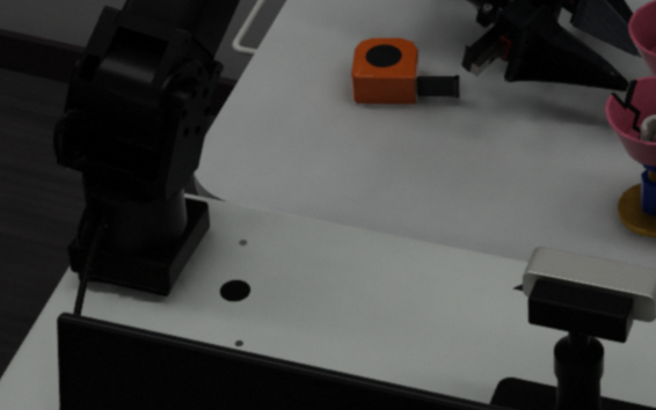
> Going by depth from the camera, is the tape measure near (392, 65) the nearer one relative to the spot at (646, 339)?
no
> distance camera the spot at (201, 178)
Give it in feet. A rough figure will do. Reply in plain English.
Around 6 feet.
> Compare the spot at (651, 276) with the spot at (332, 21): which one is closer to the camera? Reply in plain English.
That's the spot at (651, 276).
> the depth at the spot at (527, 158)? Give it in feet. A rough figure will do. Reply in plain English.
Around 6 feet.
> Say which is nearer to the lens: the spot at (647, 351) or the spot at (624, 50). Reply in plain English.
The spot at (647, 351) sits closer.
